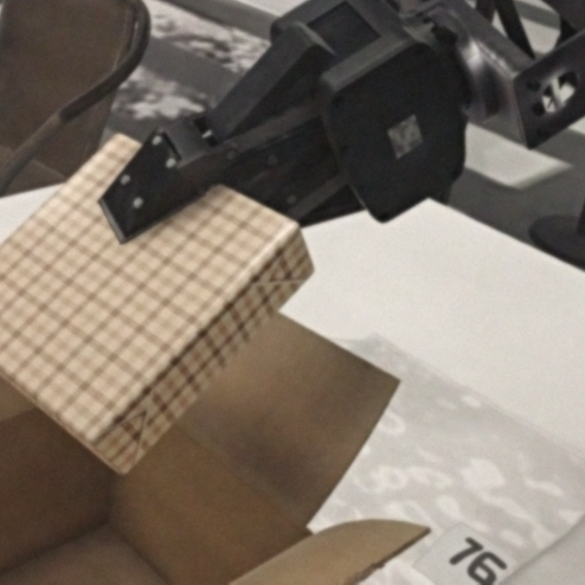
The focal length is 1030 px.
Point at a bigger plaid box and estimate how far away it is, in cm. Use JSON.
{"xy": [47, 334], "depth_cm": 36.6}
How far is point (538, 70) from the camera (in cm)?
37.0
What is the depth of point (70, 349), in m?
0.359
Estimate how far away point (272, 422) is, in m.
0.473
